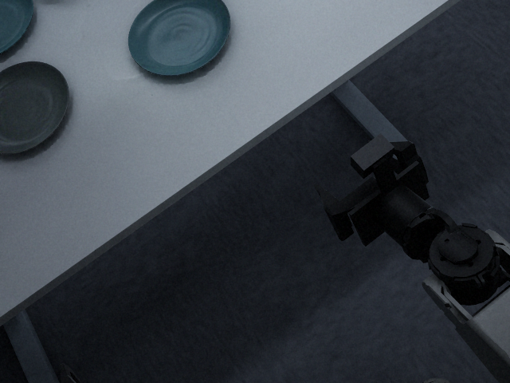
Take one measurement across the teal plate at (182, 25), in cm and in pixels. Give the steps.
True span ≈ 18.1 cm
Edge pixels: (128, 37), (227, 37)
Span in the image = 227 − 128 = 99 px
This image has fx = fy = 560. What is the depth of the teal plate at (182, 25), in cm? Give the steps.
Depth = focal length × true span / span in the image = 560 × 18.1 / 99 = 102.4 cm
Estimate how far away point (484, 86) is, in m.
1.683
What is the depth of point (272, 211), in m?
1.655
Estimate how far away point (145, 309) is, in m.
1.611
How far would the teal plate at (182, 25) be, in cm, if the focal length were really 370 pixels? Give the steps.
Depth = focal length × true span / span in the image = 370 × 18.1 / 99 = 67.6 cm
